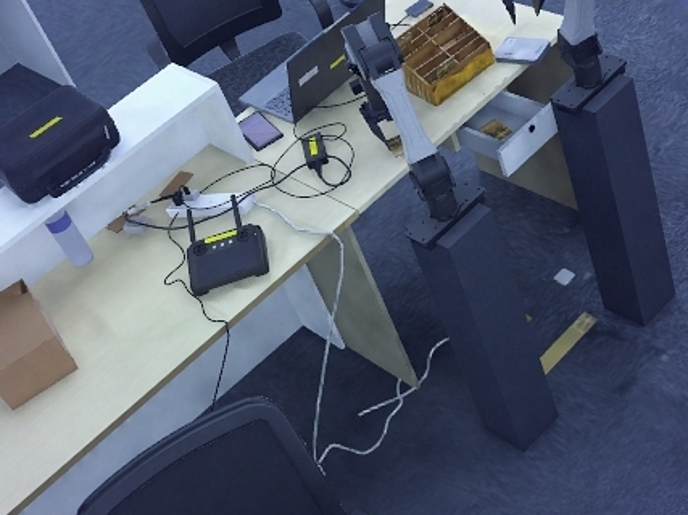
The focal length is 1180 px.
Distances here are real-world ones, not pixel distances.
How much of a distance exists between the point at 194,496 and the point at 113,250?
100.4 centimetres

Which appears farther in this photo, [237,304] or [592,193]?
[592,193]

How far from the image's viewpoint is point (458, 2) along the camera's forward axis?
10.698 ft

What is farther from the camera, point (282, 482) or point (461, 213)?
point (461, 213)

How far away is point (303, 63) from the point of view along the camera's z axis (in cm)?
292.3

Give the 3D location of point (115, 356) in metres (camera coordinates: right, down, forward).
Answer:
(-0.512, 0.222, 2.662)

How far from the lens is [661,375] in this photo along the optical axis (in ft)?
10.03

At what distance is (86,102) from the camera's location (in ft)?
9.07

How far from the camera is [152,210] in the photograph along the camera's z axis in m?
3.02

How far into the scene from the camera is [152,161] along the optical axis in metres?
3.06

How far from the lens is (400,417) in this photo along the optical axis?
3.24m

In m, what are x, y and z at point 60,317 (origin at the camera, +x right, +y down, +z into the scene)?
(-0.674, 0.144, 2.826)

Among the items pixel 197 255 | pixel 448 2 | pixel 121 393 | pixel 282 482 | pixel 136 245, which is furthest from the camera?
pixel 448 2

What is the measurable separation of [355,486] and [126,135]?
1.09 metres

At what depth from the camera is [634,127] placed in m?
2.83

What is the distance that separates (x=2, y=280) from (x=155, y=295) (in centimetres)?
42.5

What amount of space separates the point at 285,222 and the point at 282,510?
84.5 cm
